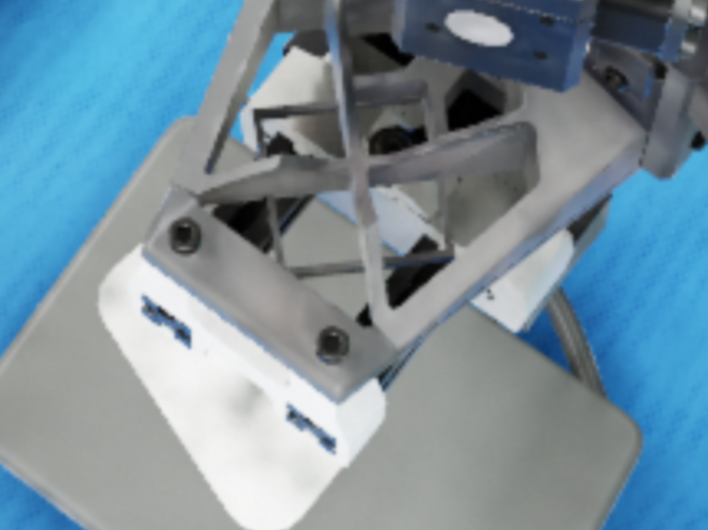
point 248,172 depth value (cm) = 56.9
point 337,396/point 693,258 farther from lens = point 693,258
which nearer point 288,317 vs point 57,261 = point 288,317
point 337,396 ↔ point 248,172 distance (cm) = 3.8
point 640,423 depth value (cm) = 69.8
